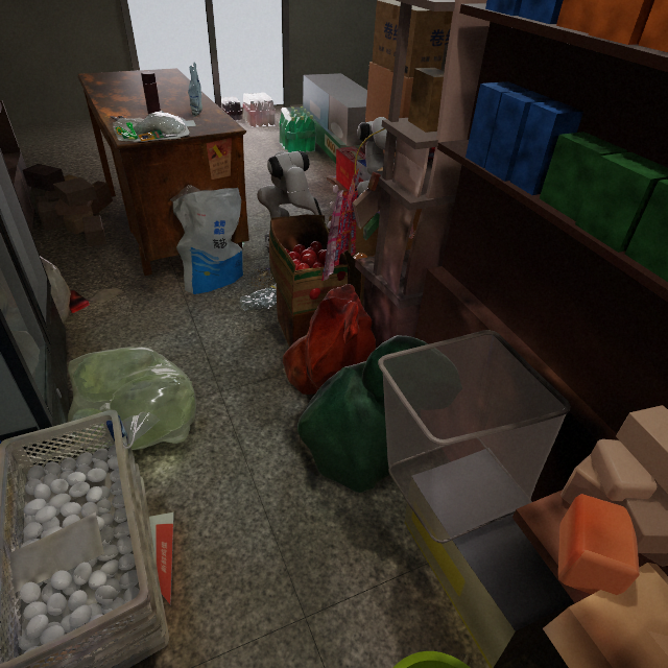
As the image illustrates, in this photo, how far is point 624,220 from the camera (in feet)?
3.299

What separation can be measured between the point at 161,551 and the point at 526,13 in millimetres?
1766

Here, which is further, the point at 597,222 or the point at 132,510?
the point at 132,510

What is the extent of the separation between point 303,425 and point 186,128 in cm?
154.2

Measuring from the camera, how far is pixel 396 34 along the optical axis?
10.083 ft

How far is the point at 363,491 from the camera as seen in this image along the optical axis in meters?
1.790

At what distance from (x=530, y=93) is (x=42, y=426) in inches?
66.84

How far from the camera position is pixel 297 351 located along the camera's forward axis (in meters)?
2.116

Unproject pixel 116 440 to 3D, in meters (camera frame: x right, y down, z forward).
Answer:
(-0.638, 0.313, 1.492)

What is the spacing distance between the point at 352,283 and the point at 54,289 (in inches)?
54.77

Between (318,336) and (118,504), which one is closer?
(118,504)

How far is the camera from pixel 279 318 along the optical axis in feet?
8.249

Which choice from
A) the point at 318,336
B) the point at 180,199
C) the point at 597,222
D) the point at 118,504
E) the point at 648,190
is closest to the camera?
the point at 648,190

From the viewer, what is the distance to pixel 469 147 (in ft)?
4.561

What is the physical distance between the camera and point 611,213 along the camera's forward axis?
3.380 feet

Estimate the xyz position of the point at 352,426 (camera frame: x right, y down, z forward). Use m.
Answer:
(0.061, 0.307, 1.691)

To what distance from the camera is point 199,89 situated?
8.262ft

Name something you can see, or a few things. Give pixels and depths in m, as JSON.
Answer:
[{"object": "white plastic bag", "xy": [201, 244], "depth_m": 2.569}]
